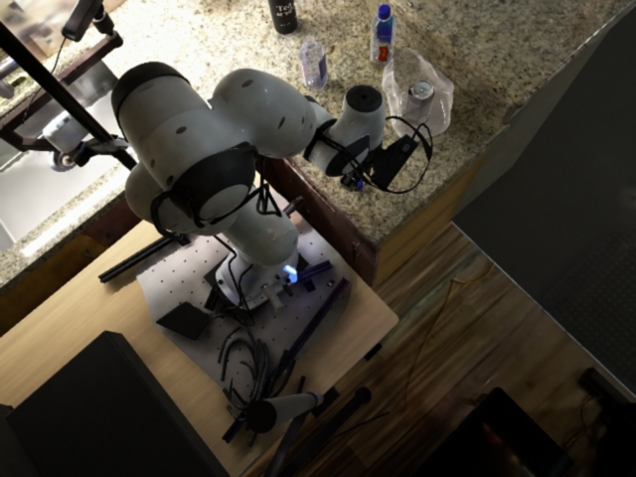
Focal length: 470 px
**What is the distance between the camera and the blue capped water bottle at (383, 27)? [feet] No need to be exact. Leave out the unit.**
4

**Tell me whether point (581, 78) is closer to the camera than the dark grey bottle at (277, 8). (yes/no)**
no

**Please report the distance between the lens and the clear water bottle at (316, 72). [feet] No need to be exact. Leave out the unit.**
4

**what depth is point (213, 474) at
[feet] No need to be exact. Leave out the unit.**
3

